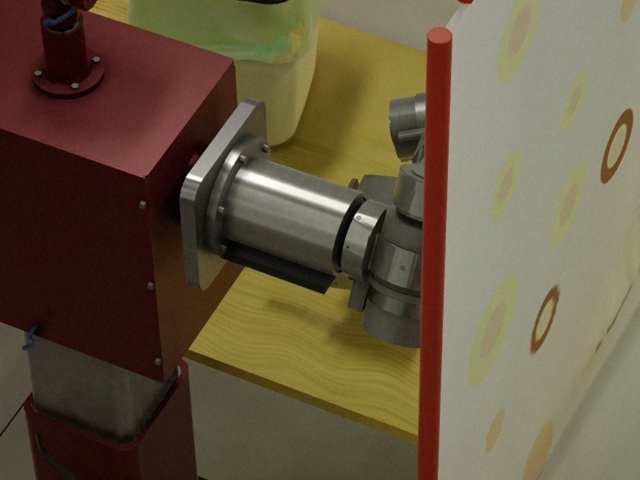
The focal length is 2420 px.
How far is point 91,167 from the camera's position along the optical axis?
218.3 cm

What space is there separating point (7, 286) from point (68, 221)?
0.507 feet

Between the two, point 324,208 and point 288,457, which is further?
point 288,457

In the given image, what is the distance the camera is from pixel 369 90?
305.2cm

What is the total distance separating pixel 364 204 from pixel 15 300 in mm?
398

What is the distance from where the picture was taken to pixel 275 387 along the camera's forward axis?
8.980 feet

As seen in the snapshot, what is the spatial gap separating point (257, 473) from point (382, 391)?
887 mm

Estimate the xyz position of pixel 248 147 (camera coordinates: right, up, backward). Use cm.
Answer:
(-6.6, 8.6, -223.4)

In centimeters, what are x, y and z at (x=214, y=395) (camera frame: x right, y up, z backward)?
(-16.0, -23.6, -367.2)

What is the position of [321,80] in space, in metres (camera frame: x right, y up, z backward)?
(0.002, 0.203, -3.067)

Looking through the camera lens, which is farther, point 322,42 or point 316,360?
point 322,42

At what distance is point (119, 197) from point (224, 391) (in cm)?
150.7

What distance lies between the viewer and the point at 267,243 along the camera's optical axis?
222.5cm

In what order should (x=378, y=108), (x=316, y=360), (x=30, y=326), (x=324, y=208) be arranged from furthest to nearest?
(x=378, y=108) > (x=316, y=360) > (x=30, y=326) > (x=324, y=208)

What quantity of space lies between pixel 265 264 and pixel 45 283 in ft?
0.767

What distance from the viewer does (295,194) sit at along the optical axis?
2.209 meters

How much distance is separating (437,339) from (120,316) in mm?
369

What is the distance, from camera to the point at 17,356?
12.242 ft

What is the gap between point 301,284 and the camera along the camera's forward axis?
224.8 cm

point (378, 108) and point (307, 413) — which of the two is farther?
point (307, 413)

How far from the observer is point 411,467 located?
11.715ft

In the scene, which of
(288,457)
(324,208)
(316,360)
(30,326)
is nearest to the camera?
(324,208)

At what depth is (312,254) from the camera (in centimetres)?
220.6
